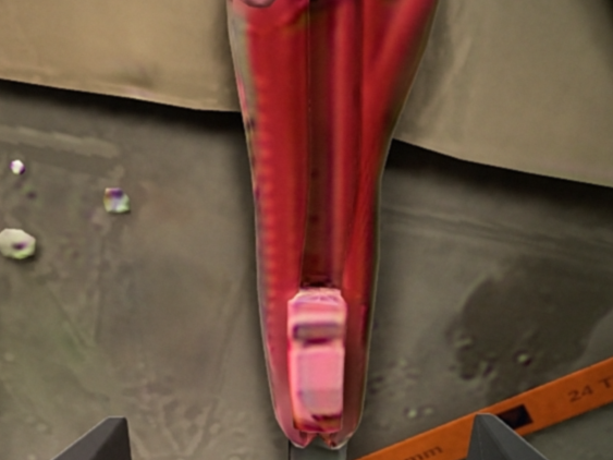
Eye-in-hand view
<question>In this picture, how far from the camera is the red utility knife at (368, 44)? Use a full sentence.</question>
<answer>From the viewpoint of this photo, the red utility knife at (368, 44) is 13.7 centimeters away.</answer>
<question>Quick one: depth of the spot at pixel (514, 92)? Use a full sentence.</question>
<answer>The camera's distance to the spot at pixel (514, 92) comes out to 15.1 centimeters.</answer>
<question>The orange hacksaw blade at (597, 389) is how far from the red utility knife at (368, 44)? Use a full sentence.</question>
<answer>A string stretched from the red utility knife at (368, 44) to the orange hacksaw blade at (597, 389) would measure 12.2 centimeters.</answer>
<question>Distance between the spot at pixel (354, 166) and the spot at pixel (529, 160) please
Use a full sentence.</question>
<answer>In the real scene, the spot at pixel (354, 166) and the spot at pixel (529, 160) are separated by 4.1 centimeters, point to point.</answer>
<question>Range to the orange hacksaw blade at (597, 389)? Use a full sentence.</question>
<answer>The camera sees the orange hacksaw blade at (597, 389) at a depth of 19.2 centimeters.</answer>
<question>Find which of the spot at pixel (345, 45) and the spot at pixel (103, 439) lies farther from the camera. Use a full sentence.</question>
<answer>Between the spot at pixel (345, 45) and the spot at pixel (103, 439), the greater distance from the camera belongs to the spot at pixel (345, 45).</answer>
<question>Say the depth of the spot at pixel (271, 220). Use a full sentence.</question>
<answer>The camera sees the spot at pixel (271, 220) at a depth of 15.8 centimeters.</answer>
